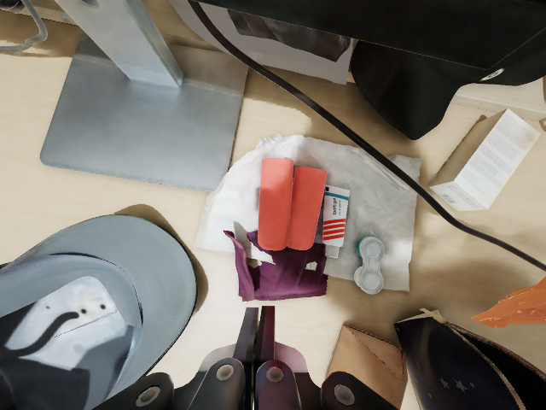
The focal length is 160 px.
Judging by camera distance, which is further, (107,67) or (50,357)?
(107,67)

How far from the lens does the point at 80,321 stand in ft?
0.632

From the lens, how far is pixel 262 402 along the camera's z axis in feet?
0.136

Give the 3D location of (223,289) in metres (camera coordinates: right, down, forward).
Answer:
(-0.063, 0.107, 0.203)

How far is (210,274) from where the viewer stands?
20.5 centimetres

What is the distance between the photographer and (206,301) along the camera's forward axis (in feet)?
0.660

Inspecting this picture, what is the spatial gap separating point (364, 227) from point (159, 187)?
280 mm

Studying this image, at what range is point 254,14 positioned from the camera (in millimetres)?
58

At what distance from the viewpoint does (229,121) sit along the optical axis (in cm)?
22.1

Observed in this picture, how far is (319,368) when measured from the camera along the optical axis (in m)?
0.195

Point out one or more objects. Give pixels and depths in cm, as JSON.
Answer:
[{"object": "orange bag", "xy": [533, 306], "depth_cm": 15.3}, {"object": "small box", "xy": [485, 149], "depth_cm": 19.6}, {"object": "red case", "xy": [278, 199], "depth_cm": 19.3}, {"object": "black cable", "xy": [429, 200], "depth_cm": 15.5}, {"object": "small toothpaste", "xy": [334, 225], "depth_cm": 19.3}, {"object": "maroon cloth", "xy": [277, 279], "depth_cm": 19.9}]

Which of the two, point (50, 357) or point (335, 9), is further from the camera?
point (50, 357)

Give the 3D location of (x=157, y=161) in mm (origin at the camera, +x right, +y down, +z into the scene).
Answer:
(-153, -57, 212)

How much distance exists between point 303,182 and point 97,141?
278 mm

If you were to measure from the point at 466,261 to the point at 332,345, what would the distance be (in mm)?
209

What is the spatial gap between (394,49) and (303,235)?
24.9 cm

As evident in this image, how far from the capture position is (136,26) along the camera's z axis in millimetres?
154

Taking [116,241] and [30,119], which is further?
[30,119]
